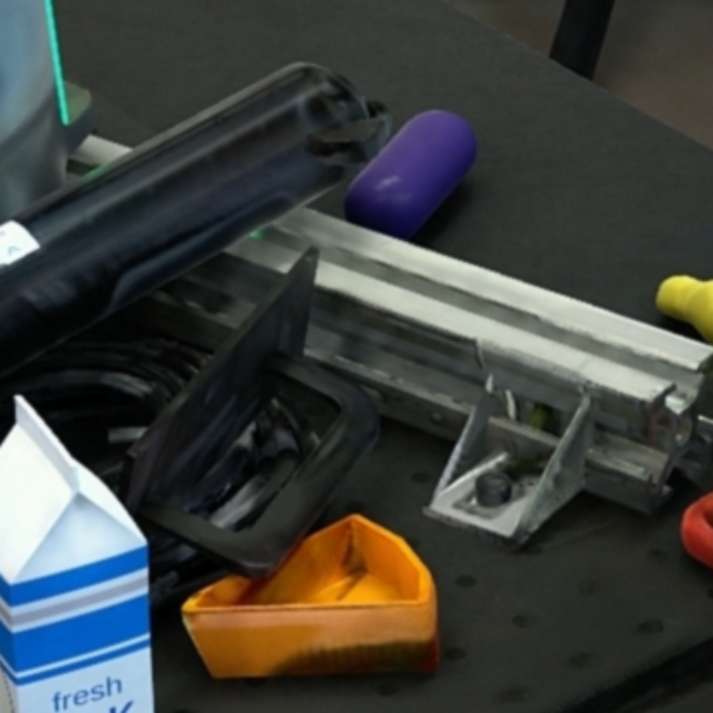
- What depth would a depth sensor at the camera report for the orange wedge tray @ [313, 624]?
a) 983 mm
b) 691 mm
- a)
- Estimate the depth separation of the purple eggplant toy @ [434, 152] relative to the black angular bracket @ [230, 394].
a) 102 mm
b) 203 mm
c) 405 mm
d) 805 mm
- b)
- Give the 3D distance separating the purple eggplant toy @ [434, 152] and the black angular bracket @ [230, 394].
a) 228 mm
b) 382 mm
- a)
